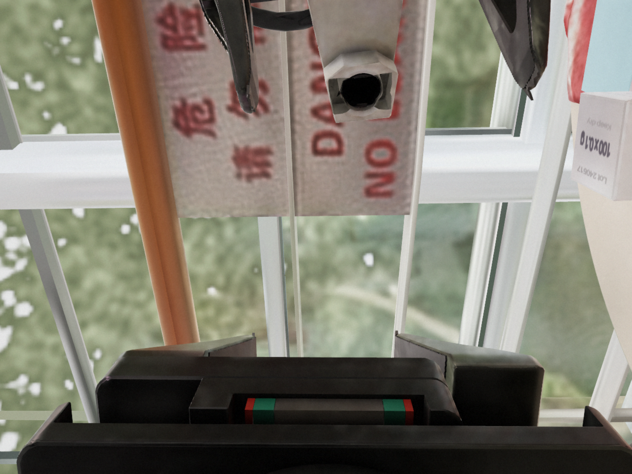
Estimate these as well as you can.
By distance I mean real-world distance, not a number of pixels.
direct distance the spot at pixel (451, 452)–the spot at pixel (137, 381): 2.3 inches
distance the spot at pixel (421, 422) to the spot at pixel (414, 349): 2.0 inches
3D distance between the spot at pixel (188, 391) and the spot at pixel (308, 442): 1.2 inches
